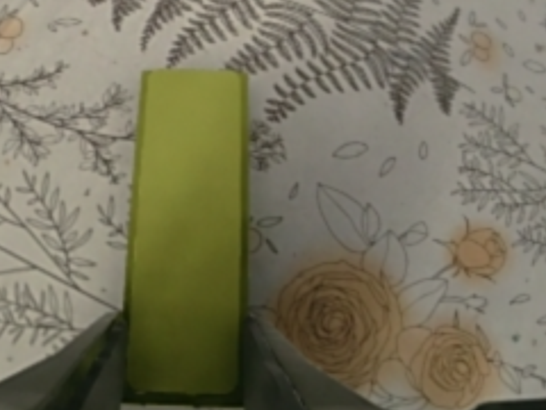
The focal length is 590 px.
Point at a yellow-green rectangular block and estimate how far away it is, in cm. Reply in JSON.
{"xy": [201, 340], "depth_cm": 13.9}
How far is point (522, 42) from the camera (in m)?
0.199
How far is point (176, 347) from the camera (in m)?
0.139
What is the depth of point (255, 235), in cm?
18.2
